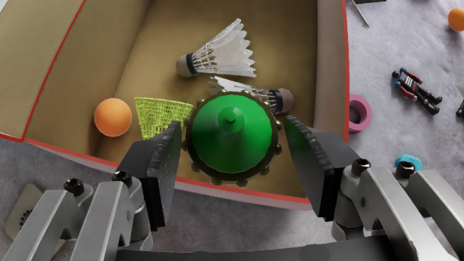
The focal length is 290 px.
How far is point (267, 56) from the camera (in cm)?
31.8
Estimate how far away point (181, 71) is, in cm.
30.3
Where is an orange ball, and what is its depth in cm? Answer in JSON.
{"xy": [109, 116], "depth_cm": 27.1}
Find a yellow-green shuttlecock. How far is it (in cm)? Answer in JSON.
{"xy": [188, 109], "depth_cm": 27.0}
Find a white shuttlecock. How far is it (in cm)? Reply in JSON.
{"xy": [236, 57], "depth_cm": 26.9}
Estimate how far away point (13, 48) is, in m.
0.250
